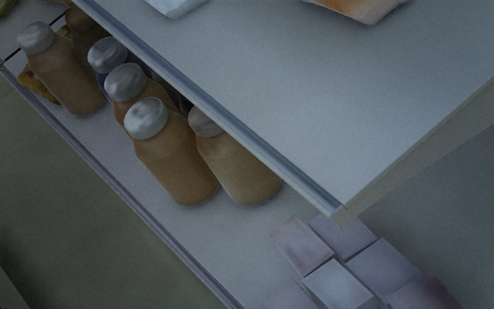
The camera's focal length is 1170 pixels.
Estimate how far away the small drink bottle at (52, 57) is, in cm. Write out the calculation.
Actual span ≈ 12.9 cm
Edge pixels: (32, 22), (85, 114)
Span in the image = √((85 - 32)² + (114 - 22)²) = 106 px
Distance = focal length · actual span / span in the image = 1170 · 12.9 / 106 = 142.4 cm
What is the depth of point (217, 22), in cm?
83.1
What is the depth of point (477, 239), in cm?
105.5
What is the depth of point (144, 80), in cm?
120.3
